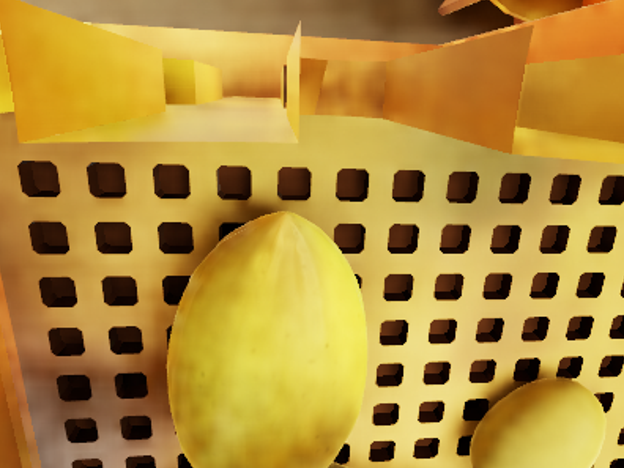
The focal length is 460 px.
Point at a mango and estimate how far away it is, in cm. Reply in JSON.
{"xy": [289, 336], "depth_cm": 11.3}
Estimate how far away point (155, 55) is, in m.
0.03
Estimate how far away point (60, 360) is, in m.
0.16
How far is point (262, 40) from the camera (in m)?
0.07
